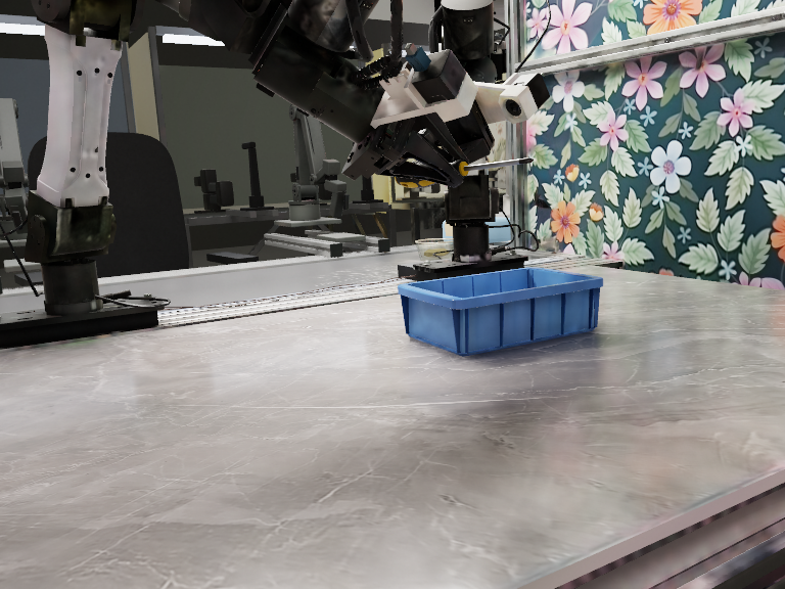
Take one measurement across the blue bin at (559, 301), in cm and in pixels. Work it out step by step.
Actual size ≈ 22.0 cm
Edge pixels: (404, 323), (599, 298)
Size in the image = √((599 − 404)² + (323 − 298)²) = 197 px
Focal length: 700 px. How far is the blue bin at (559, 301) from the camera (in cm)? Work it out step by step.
Distance from the camera = focal length × actual size / size in the image = 700 × 22.0 / 197 = 78.2 cm
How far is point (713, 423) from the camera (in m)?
0.500
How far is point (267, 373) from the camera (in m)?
0.674
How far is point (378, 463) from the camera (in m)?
0.453
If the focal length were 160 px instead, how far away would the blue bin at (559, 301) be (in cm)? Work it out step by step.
Distance from the camera = focal length × actual size / size in the image = 160 × 22.0 / 197 = 17.9 cm
